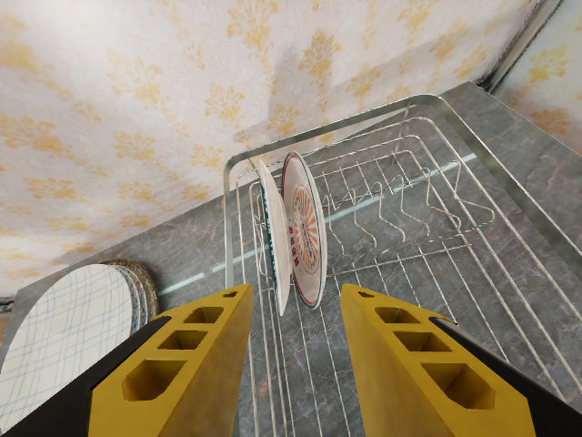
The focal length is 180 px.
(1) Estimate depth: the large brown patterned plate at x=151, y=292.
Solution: 32.8 centimetres.
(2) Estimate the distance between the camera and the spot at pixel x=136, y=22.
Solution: Somewhere near 17.1 centimetres.
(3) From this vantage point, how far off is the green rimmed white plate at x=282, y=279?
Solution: The green rimmed white plate at x=282, y=279 sits about 15.1 centimetres away.
